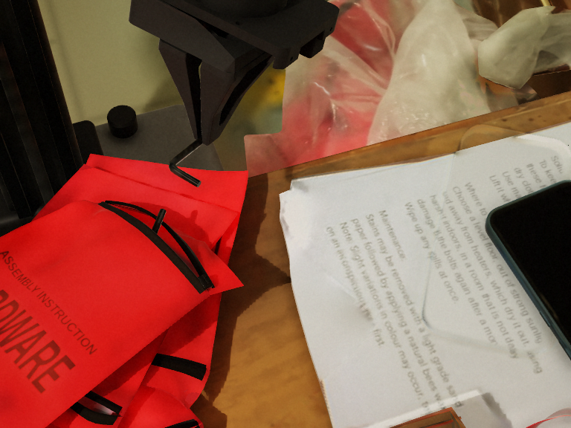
Between the point at 104,339 and the point at 108,157, the one that lies farther from the camera is the point at 108,157.
Weighing the point at 484,357 against the point at 339,131 for camera distance, the nearer is the point at 484,357.
The camera sees the point at 9,253 at a depth of 61.9cm.
The range from the camera to the point at 352,180 is 73.8cm.
